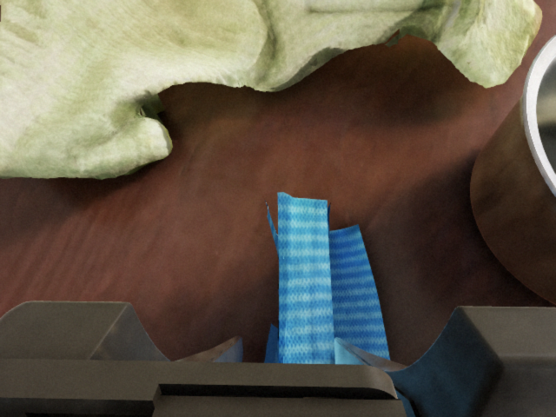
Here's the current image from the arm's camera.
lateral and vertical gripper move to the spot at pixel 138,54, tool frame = Left 102 millimeters, up 126 millimeters
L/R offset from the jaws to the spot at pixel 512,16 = Right 149 millimeters
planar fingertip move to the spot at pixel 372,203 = Right 56 millimeters, up 38 millimeters
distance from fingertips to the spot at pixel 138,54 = 205 millimeters
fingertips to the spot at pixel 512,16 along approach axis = 143 millimeters
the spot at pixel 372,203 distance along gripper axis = 81 millimeters
